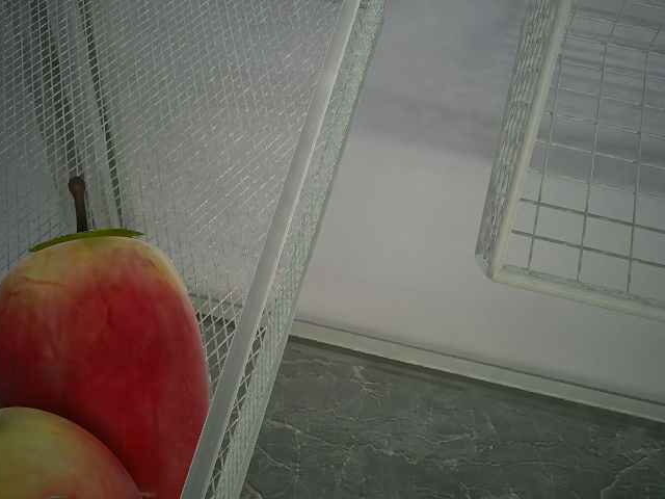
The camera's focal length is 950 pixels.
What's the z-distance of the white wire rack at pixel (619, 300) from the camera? 0.258 m
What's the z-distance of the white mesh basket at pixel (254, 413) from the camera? 0.242 m
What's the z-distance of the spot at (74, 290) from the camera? 0.224 m
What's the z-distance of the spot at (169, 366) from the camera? 0.226 m
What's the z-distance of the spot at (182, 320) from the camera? 0.232 m
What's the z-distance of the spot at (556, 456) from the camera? 0.560 m
